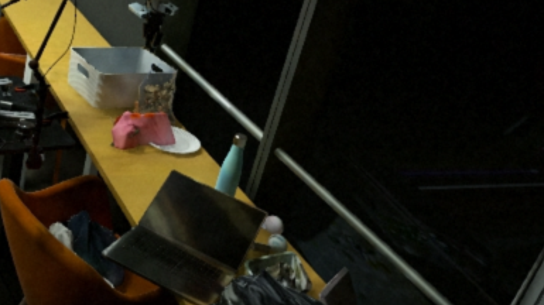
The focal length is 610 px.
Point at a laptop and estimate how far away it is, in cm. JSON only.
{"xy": [221, 230], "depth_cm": 176.4}
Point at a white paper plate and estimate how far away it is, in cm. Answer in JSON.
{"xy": [181, 146], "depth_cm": 235.7}
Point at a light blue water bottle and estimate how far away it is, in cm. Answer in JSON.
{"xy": [222, 184], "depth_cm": 196.7}
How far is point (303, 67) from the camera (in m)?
2.015
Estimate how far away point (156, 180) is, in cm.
207.6
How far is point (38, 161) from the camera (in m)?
2.278
